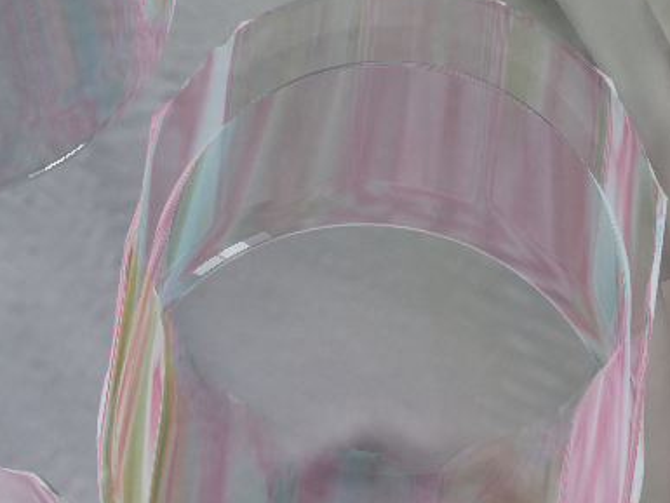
The depth of point 110,284 is 38 cm.
The image puts point 101,187 at a depth of 39 cm.
Measured from the camera, point 46,430 is 37 cm away.
Point 20,326 and point 636,89 sit about 10 cm from each other.
